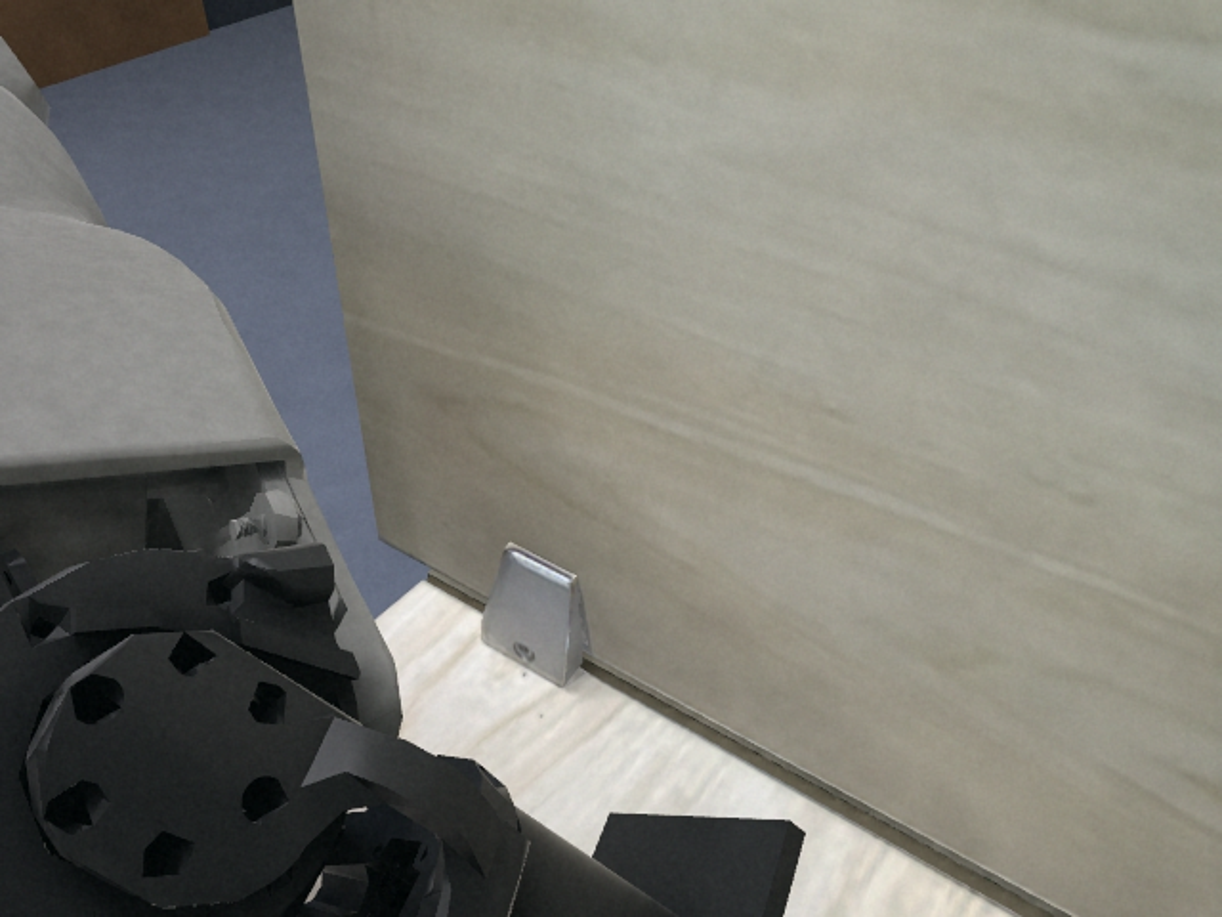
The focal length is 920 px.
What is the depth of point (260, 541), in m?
0.18
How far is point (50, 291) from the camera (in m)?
0.20
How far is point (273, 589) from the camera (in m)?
0.15
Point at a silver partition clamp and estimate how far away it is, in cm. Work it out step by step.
Position in the image: (543, 602)
Edge pixels: (490, 589), (580, 636)
Span in pixels = sqrt((580 - 490)**2 + (636 - 589)**2) = 102 px
True span ~ 4.4 cm
Depth = focal length * true span / span in pixels = 920 * 4.4 / 102 = 39.7 cm
